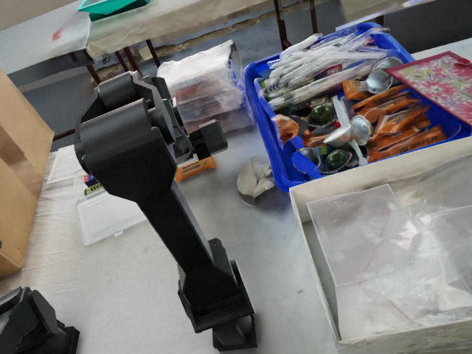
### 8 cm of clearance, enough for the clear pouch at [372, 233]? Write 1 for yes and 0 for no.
0

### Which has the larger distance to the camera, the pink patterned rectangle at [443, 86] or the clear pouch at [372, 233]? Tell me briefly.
Farther: the pink patterned rectangle

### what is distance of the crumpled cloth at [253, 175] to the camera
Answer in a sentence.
I'd say 75.2 cm.

